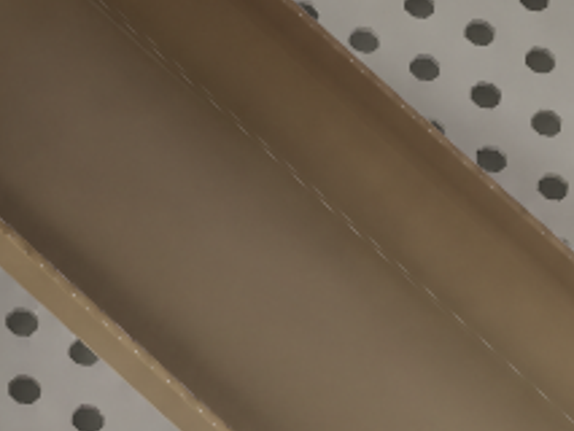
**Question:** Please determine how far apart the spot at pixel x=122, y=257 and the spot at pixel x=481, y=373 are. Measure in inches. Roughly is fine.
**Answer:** 2 inches

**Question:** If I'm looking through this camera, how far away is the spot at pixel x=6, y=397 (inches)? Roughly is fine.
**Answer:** 22 inches

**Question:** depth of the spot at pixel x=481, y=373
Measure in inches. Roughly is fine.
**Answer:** 18 inches

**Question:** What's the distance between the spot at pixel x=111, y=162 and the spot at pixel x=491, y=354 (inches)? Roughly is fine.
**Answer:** 2 inches

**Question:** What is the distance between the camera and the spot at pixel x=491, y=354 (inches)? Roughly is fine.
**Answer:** 18 inches

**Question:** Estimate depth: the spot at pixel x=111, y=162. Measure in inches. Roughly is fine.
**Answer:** 18 inches

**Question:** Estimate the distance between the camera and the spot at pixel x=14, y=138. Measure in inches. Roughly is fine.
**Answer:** 17 inches

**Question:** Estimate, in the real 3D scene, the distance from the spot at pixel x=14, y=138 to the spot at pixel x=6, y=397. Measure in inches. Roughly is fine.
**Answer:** 5 inches

